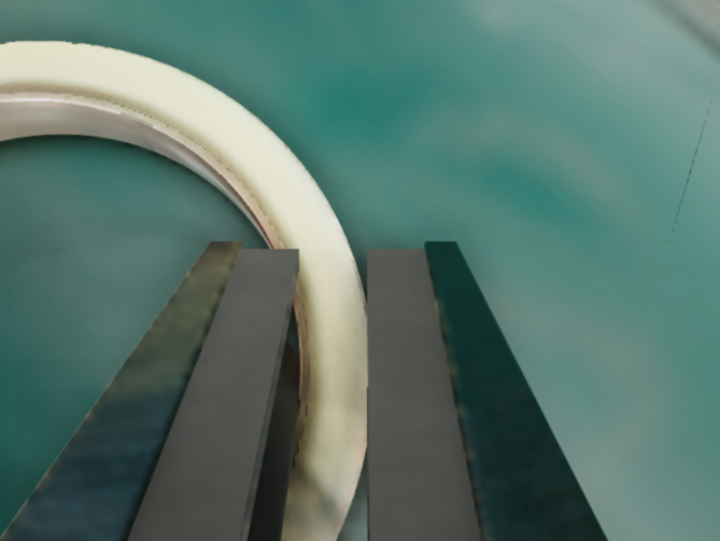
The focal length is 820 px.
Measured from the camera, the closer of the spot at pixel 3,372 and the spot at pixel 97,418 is the spot at pixel 97,418.
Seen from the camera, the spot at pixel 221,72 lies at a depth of 13 centimetres.
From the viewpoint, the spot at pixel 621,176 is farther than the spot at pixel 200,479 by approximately 7 centimetres.
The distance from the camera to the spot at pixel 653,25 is 13 centimetres.
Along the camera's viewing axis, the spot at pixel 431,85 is 13 centimetres out.
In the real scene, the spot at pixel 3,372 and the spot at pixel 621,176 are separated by 10 centimetres, point to point.
